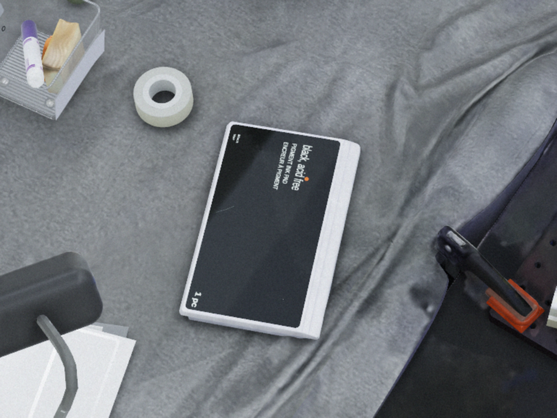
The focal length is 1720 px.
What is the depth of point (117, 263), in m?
1.511
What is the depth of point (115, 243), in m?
1.521
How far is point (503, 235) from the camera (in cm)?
150.8
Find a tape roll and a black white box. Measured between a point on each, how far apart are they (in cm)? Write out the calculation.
Tape roll: at (172, 77), depth ~ 157.3 cm
Black white box: at (265, 226), depth ~ 150.3 cm
Difference in the image plane ~ 16.1 cm
Depth difference = 157.3 - 150.3 = 7.0 cm
Straight-line distance = sqrt(difference in the image plane**2 + depth difference**2) = sqrt(16.1**2 + 7.0**2) = 17.6 cm
